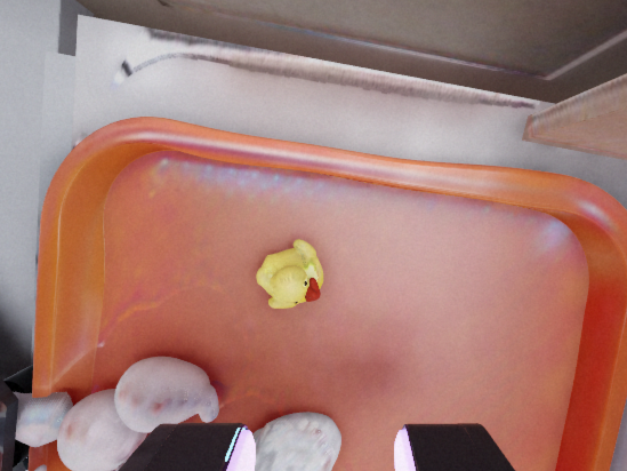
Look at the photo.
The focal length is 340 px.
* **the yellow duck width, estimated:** 2.9 cm.
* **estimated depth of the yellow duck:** 14.9 cm.
